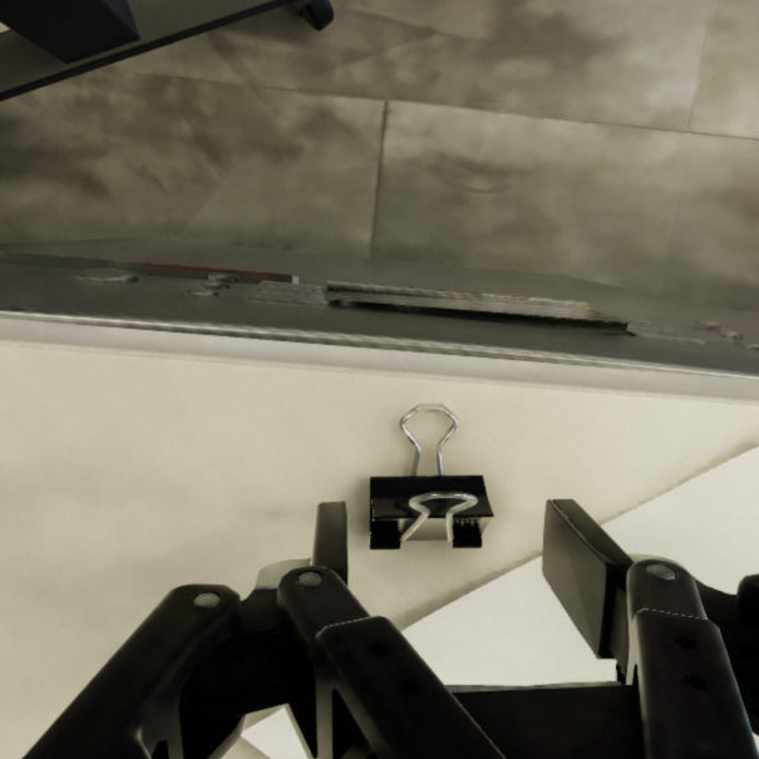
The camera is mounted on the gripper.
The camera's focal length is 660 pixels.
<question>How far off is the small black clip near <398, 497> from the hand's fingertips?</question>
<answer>15 mm.</answer>
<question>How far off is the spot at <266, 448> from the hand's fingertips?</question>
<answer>54 mm.</answer>
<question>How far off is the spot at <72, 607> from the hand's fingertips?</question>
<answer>114 mm.</answer>
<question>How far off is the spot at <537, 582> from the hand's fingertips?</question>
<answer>45 mm.</answer>
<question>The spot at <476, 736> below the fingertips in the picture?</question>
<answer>Yes.</answer>
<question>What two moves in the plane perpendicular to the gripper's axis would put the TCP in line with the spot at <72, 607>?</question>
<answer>Left: 107 mm, down: 33 mm.</answer>
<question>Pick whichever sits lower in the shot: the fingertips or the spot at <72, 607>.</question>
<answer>The spot at <72, 607>.</answer>
